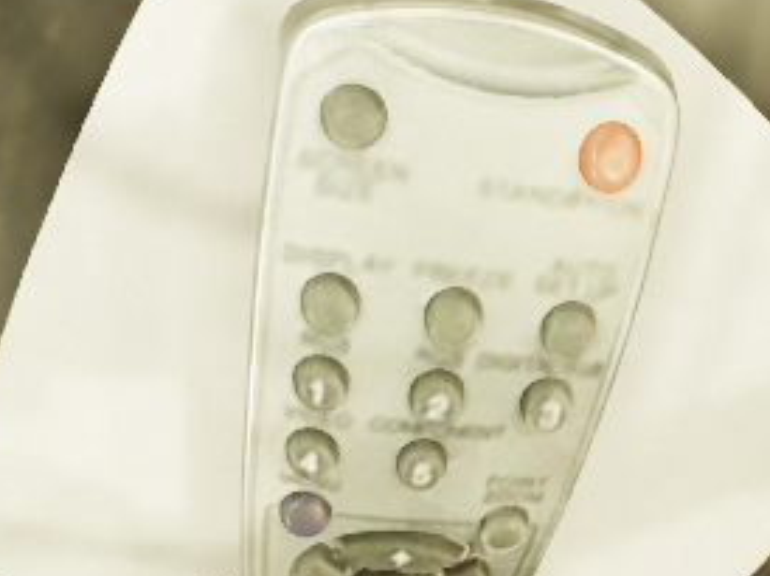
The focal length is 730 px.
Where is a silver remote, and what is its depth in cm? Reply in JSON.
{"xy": [428, 184], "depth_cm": 7.5}
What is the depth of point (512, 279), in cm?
8.0
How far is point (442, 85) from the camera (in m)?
0.069
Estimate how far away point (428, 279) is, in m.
0.080
